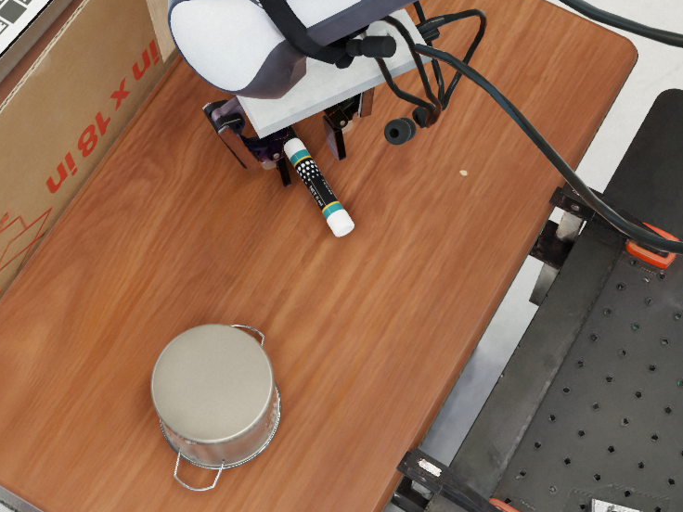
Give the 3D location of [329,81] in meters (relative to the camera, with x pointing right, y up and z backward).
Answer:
(-0.008, 0.119, -0.880)

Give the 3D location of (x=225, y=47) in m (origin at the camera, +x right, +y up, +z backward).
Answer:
(-0.067, 0.120, -0.745)

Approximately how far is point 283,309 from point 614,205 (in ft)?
0.921

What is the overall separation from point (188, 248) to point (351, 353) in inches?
6.34

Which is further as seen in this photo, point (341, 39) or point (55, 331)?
point (55, 331)

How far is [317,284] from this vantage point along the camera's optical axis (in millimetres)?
1043

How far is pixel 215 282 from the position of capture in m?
1.044

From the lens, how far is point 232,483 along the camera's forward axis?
97.8cm

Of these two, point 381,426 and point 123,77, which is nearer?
point 381,426

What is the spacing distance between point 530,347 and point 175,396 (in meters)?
0.295

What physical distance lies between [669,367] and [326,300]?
0.278 metres

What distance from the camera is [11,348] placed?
1021 millimetres

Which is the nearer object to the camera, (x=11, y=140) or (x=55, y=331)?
(x=11, y=140)

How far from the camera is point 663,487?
986 mm

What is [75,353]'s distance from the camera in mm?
1019

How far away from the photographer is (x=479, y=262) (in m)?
1.051

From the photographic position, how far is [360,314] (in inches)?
40.65
